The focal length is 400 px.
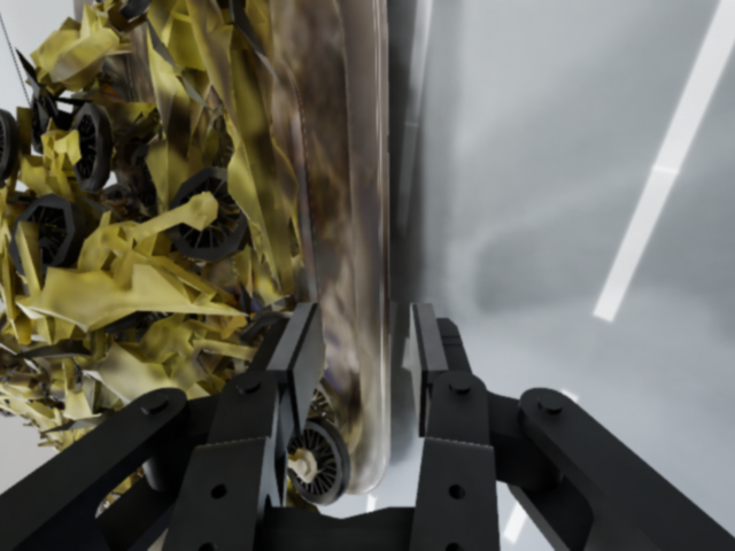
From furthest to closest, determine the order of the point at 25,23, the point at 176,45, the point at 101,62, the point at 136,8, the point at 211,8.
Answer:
the point at 25,23, the point at 101,62, the point at 136,8, the point at 176,45, the point at 211,8

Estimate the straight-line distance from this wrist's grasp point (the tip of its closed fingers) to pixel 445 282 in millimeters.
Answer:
35

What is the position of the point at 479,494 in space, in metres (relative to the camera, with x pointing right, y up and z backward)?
(0.017, -0.033, -0.060)

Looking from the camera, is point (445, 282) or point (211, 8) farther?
point (445, 282)

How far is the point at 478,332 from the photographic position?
0.455 feet

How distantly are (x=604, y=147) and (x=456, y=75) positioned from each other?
4.5 centimetres

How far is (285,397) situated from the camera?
0.098m

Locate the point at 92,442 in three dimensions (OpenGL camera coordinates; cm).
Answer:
(-5.2, -3.2, -7.9)

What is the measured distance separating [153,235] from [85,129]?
2.52 inches

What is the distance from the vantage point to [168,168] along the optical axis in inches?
6.57

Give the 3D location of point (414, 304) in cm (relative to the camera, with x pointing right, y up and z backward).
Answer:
(1.5, -0.9, -12.6)

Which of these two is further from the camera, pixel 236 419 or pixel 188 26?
pixel 188 26

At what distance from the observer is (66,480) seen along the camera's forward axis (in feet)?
0.236

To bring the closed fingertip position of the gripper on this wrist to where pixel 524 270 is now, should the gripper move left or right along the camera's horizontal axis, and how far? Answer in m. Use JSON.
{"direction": "right", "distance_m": 0.048}

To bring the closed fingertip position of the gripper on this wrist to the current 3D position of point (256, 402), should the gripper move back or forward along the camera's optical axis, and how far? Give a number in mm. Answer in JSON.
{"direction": "back", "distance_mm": 43}

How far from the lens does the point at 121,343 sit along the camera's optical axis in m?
0.170

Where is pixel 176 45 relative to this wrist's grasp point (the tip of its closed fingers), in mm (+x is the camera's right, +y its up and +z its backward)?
(-62, 95, -5)

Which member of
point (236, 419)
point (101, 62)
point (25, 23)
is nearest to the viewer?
point (236, 419)

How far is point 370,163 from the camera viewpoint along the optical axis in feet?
0.403

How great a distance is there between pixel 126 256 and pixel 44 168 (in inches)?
3.76

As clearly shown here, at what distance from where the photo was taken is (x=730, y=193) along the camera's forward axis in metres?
0.080

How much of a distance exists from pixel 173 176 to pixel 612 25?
6.21 inches

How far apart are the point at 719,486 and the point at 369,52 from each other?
14.8cm

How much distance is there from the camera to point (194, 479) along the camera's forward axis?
65mm

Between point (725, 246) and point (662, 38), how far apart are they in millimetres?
46

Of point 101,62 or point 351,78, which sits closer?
point 351,78

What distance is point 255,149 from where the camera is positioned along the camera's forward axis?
11.9 cm
